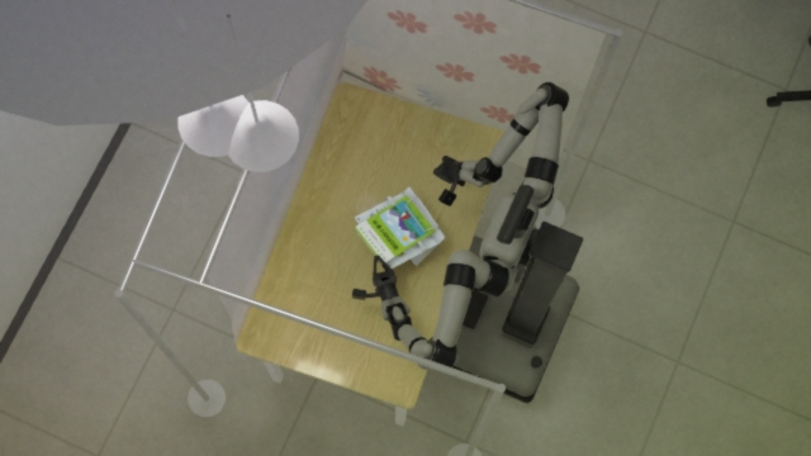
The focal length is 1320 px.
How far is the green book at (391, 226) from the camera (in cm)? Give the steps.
Real size ≈ 15.0 cm
Endpoints: (382, 210), (406, 249)
Size in the image = √((406 - 382)² + (249 - 210)²) = 46 px
Depth = focal length · real size / size in the image = 1320 · 15.0 / 46 = 430.4 cm
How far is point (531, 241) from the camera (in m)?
3.898
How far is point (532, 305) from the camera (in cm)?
429.3
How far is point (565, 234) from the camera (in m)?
3.785
